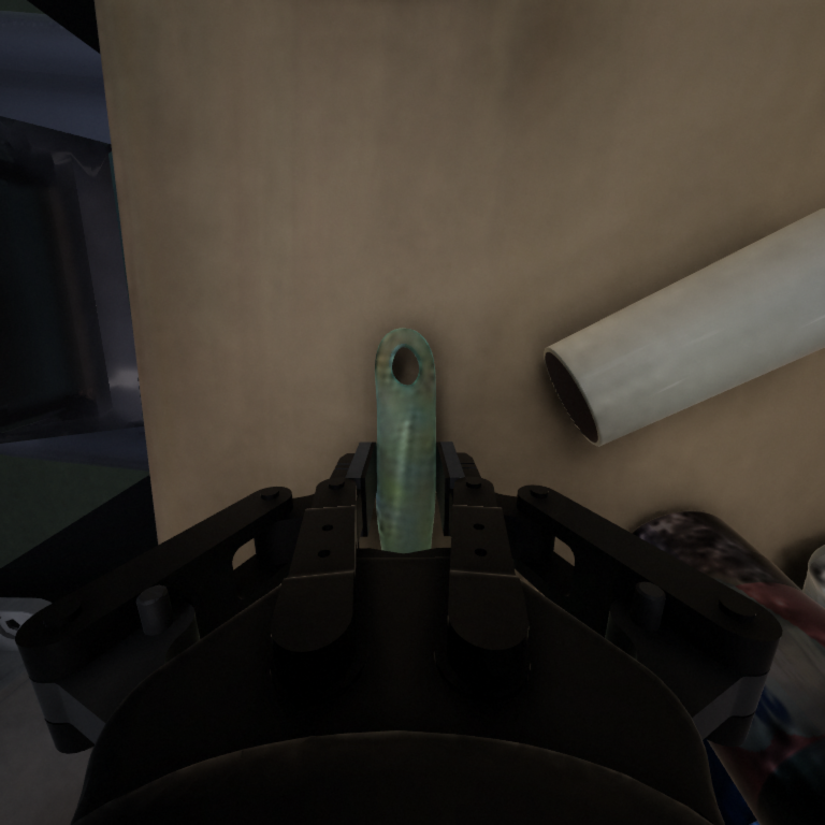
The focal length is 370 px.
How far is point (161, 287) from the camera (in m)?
0.162
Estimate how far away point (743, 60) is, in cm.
12.9
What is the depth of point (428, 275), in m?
0.155
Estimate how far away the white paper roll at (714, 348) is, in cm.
12.8
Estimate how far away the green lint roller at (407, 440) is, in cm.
15.3
